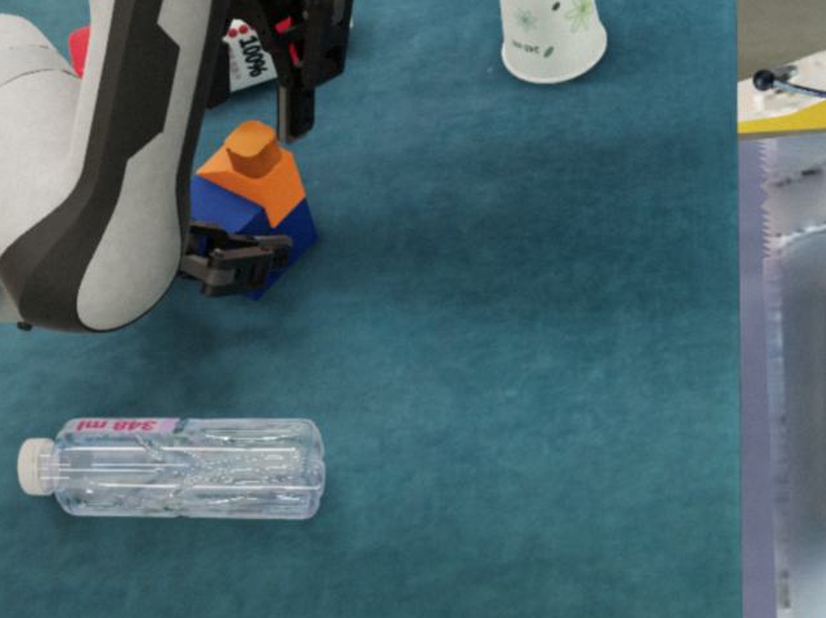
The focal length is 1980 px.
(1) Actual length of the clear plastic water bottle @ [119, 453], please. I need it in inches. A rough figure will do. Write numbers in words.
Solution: seven inches
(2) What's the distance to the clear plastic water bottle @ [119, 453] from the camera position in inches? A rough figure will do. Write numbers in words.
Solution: forty-five inches
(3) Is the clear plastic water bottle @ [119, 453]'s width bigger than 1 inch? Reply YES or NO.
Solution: YES
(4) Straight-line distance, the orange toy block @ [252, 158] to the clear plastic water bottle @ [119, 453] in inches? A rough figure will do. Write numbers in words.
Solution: eight inches
